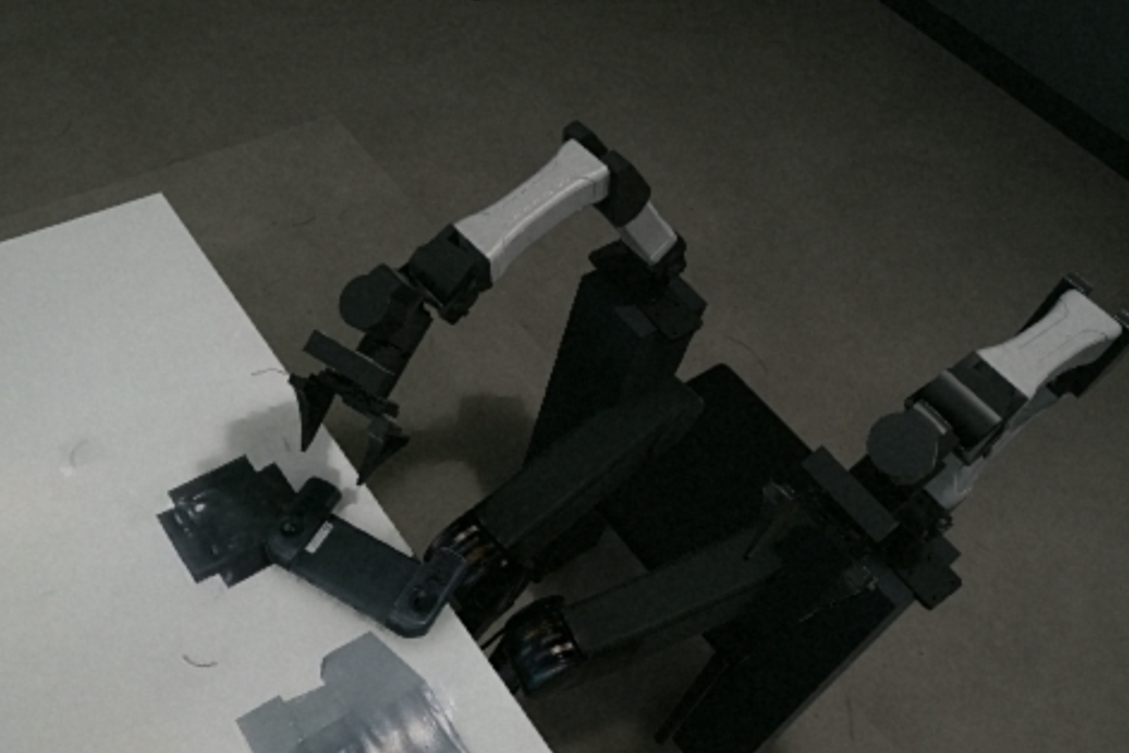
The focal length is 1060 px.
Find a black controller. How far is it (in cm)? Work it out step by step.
Position in the image: (412, 598)
Endpoints: (282, 510), (445, 604)
Span in the image = sqrt((445 - 282)^2 + (604 - 510)^2) = 188 px
Actual span ≈ 22.2 cm
Depth = focal length * actual span / span in the image = 1060 * 22.2 / 188 = 125.2 cm
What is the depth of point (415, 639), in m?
1.202
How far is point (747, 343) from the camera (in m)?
2.632
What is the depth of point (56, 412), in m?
1.313
